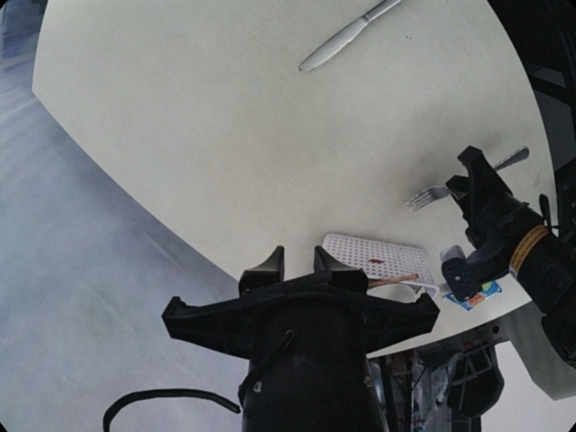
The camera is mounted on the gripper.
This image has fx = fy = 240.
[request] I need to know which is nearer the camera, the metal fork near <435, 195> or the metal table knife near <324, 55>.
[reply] metal table knife
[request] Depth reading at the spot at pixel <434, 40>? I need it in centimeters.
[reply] 19.9
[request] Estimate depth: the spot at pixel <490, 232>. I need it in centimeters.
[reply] 17.2
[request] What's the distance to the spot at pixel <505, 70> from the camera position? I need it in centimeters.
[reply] 18.5
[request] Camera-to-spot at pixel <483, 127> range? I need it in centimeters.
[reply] 24.3
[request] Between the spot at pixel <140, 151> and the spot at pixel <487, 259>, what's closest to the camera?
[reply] spot at pixel <487, 259>
